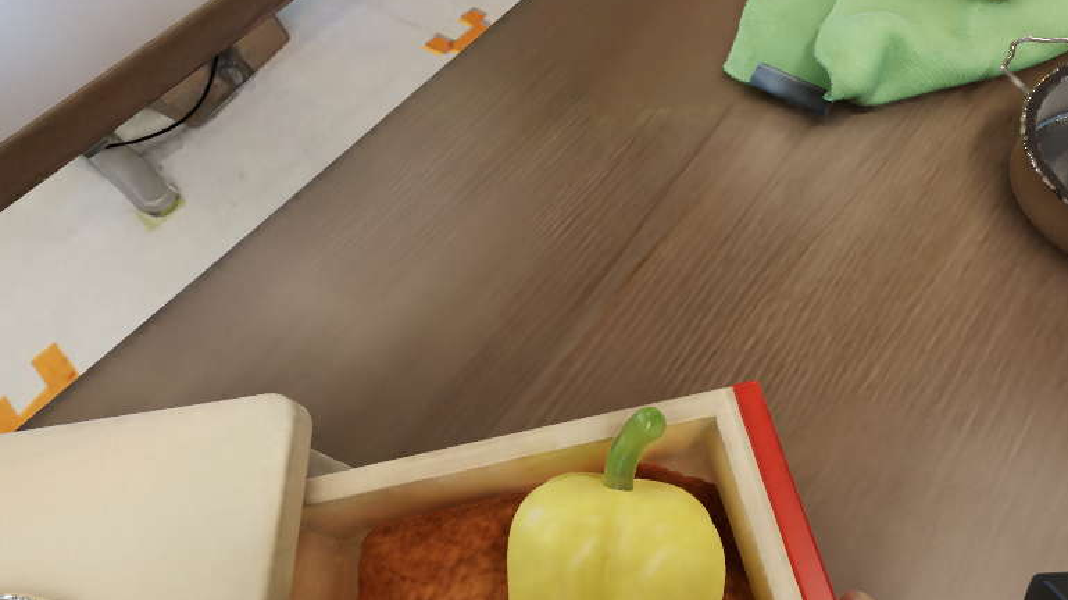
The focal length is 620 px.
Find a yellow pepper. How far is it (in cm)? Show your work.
Position in the image: (577, 557)
Edges: (508, 575), (724, 581)
Size in pixels = sqrt((724 - 508)**2 + (581 - 575)**2) = 216 px
Physical size ~ 4.2 cm
Distance = focal length * physical size / size in pixels = 620 * 4.2 / 216 = 12.1 cm
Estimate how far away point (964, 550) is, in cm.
19.8
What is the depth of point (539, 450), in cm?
14.3
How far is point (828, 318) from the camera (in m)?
0.245
